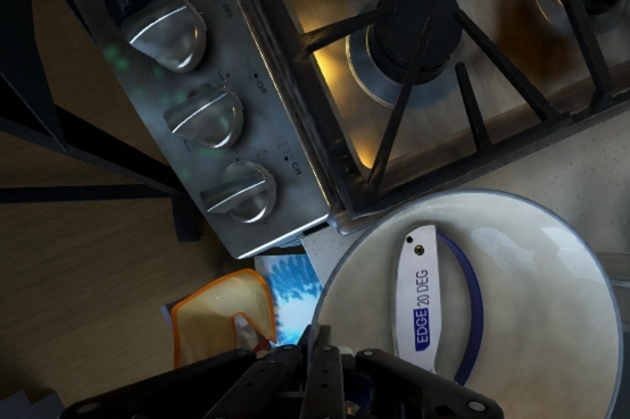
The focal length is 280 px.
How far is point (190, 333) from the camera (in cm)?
76.0
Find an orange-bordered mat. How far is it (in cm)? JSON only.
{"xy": [212, 321], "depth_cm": 87.1}
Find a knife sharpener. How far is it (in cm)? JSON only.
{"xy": [414, 261], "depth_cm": 19.1}
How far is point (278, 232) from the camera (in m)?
0.243
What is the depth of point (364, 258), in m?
0.197
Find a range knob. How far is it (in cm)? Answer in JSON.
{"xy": [185, 47], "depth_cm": 21.9}
